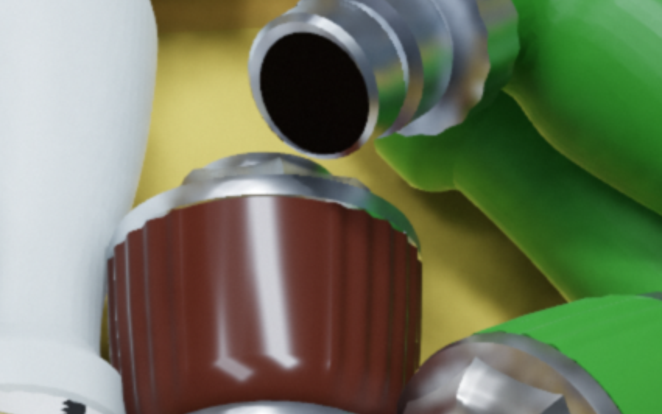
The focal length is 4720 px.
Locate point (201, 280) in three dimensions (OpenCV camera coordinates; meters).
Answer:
(-0.014, 0.008, 0.510)

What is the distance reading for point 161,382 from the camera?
0.509 metres

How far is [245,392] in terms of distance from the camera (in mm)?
504

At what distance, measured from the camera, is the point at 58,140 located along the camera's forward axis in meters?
0.527

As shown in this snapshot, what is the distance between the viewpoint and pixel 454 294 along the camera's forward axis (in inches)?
21.92

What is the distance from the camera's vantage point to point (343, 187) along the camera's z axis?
516 mm

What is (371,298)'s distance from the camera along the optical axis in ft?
1.683

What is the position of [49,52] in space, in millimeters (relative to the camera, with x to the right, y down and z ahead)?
(-32, -17, 531)

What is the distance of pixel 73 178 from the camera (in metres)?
0.526

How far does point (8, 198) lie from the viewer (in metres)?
0.523

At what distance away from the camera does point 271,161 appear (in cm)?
52.1
